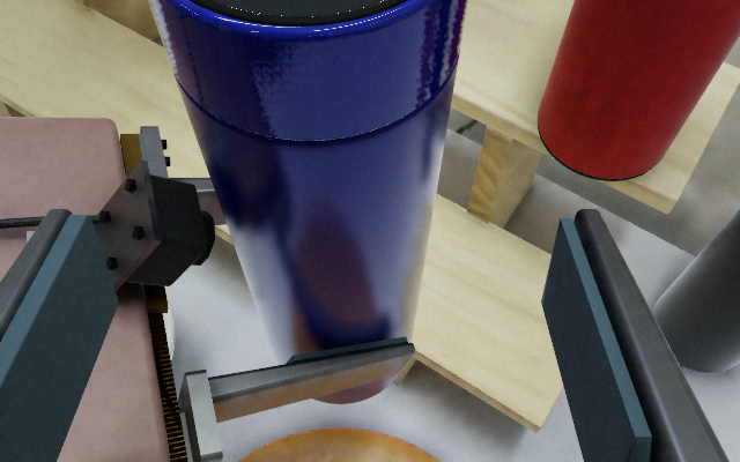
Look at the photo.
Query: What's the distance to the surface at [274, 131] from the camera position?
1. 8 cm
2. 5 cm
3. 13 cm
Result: 3
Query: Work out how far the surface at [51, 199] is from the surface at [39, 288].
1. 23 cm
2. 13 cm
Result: 2
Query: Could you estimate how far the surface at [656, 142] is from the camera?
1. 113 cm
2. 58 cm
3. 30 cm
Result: 3
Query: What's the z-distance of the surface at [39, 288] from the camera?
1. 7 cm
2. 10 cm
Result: 2
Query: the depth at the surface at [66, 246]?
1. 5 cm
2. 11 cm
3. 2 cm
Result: 2
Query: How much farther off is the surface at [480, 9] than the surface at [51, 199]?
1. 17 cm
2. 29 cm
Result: 1
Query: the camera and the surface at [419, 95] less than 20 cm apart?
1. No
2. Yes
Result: 2
